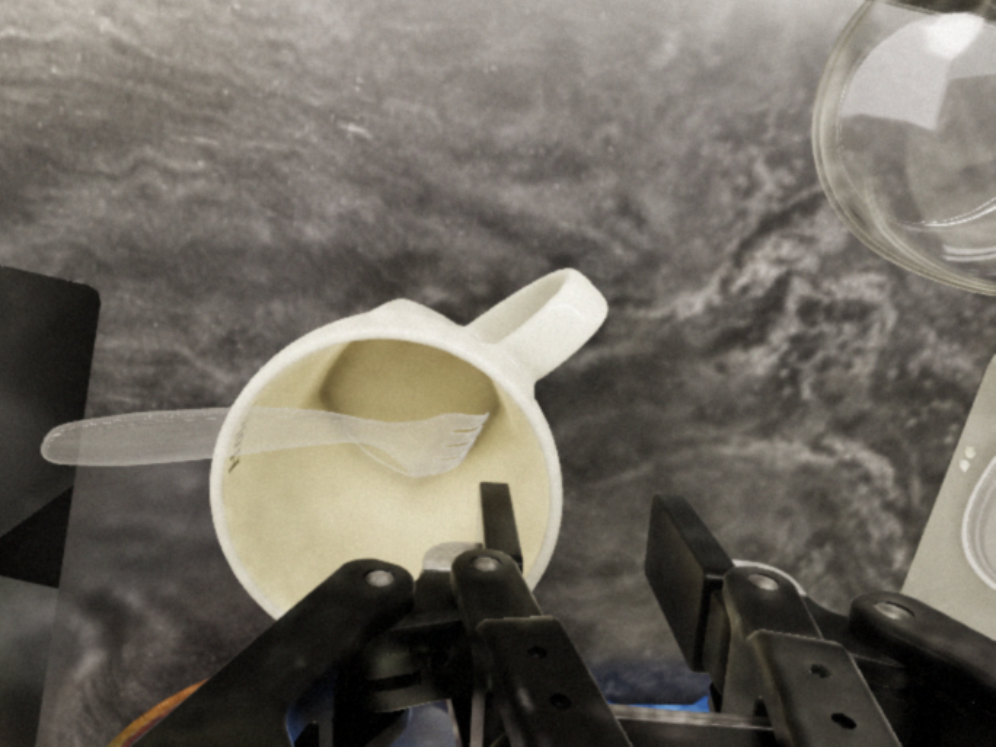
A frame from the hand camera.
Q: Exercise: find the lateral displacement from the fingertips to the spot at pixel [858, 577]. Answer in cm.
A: Right 14.5 centimetres
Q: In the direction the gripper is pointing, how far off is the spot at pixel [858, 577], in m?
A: 0.123 metres
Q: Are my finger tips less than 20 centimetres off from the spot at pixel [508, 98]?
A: Yep
